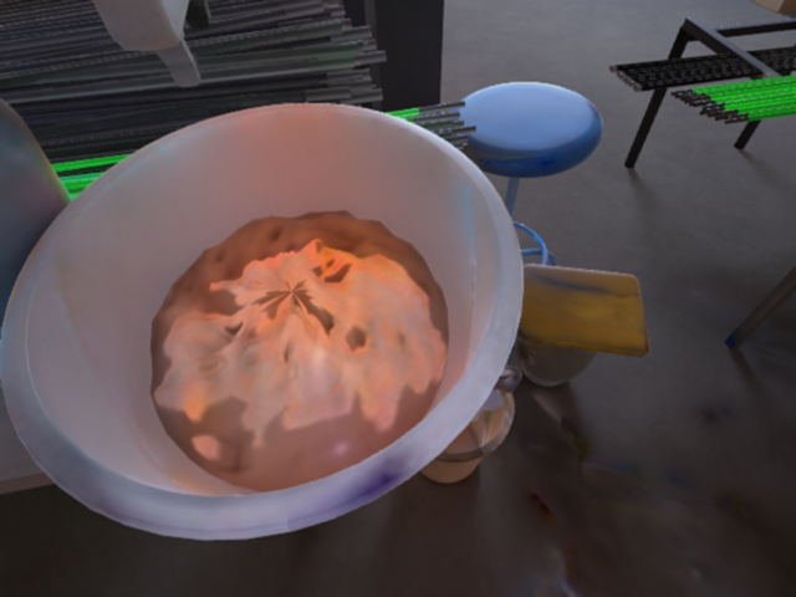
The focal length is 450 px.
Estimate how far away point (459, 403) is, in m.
0.166
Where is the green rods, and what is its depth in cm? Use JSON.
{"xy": [780, 88], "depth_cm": 106.9}
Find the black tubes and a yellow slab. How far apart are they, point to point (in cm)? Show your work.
Black tubes: pixel (662, 69), depth: about 117.6 cm
Yellow slab: pixel (571, 307), depth: about 97.3 cm
Difference across the image: about 70.1 cm
Depth difference = 117.6 - 97.3 = 20.3 cm
Distance = sqrt(difference across the image^2 + depth difference^2) = sqrt(70.1^2 + 20.3^2) = 73.0 cm
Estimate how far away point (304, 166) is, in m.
0.334
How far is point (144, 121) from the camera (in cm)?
51.3
